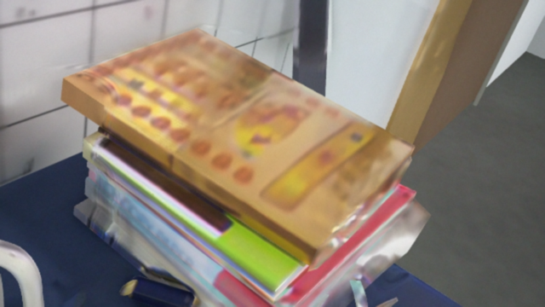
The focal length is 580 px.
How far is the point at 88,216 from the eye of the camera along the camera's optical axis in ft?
1.76

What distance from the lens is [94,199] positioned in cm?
54.4

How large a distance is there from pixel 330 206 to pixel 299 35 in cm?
43.6

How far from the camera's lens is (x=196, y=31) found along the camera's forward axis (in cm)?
67.2

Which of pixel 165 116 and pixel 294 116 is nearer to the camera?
pixel 165 116

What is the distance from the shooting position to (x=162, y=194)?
18.58 inches

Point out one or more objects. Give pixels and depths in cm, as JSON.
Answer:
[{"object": "white mug", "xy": [33, 294], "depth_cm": 37.4}, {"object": "small dark cylinder", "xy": [170, 296], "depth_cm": 47.6}]

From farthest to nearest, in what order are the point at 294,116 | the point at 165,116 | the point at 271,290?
the point at 294,116 → the point at 165,116 → the point at 271,290

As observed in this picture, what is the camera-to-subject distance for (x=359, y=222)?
1.591 feet

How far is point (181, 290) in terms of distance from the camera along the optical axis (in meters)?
0.48

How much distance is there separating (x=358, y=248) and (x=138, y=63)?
0.28 metres

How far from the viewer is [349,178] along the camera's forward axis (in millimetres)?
510

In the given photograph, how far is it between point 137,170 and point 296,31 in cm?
43.4

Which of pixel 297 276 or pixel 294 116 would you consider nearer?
pixel 297 276

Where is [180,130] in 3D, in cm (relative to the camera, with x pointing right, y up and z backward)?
(-8.0, 2.0, -50.5)

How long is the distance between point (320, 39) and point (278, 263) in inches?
21.59

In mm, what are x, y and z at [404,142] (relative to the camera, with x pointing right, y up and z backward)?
(134, 11, -586)

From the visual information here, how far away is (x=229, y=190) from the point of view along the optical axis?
0.46 meters
